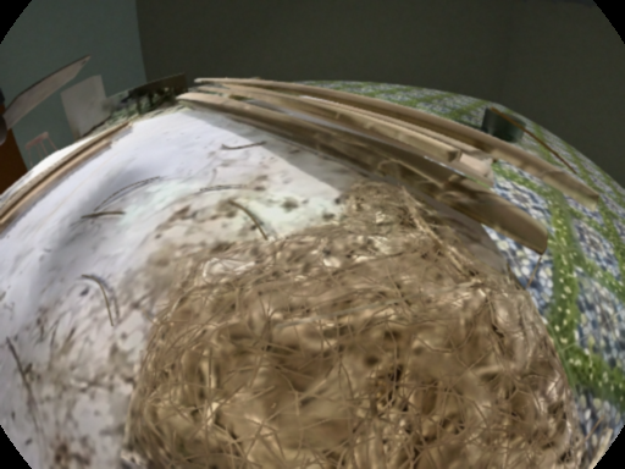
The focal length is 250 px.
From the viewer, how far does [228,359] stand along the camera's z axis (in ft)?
0.18

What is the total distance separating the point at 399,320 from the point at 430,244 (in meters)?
0.05

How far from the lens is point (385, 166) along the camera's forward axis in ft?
0.45

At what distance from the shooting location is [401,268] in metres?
0.09

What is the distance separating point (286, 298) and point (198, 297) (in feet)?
0.11

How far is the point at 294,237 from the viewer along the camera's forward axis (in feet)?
0.38

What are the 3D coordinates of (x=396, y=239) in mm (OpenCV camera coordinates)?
(36, 2, 106)

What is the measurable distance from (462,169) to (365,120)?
0.08 meters

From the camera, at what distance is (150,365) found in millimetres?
62

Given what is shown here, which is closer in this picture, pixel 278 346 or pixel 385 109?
pixel 278 346

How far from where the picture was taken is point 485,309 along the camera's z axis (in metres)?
0.07

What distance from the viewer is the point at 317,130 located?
18.0cm

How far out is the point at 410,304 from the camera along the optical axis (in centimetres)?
8.0

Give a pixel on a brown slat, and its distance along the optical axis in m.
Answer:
(440,147), 0.111 m

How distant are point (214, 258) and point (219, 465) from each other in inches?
2.97

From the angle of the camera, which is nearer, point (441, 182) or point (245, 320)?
point (245, 320)

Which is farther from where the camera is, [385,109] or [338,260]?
[385,109]

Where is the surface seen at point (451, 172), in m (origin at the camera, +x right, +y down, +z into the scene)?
(0.082, -0.037, 0.131)
